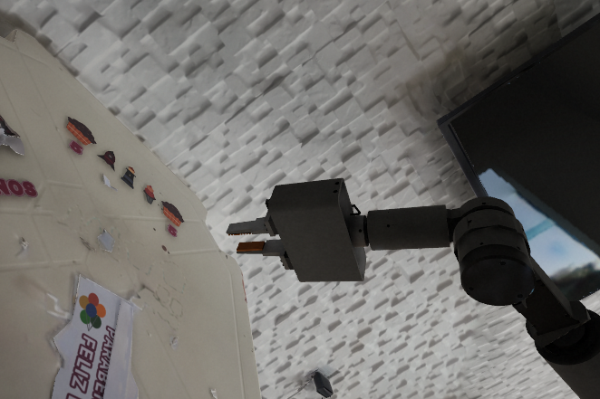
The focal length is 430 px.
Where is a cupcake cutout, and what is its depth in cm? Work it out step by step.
Location: (72, 124)
Opposite edges: (68, 119), (92, 143)
Apparent span = sqrt((92 - 68)^2 + (143 - 119)^2) = 34 px
Actual span ≈ 4.5 cm
Distance = focal length * actual span / apparent span = 430 * 4.5 / 34 = 56.9 cm
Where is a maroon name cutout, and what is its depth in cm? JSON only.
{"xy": [16, 189], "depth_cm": 41.8}
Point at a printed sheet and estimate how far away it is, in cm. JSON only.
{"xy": [77, 373], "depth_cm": 35.1}
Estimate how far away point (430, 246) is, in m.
0.465
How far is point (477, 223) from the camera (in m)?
0.411
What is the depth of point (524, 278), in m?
0.369
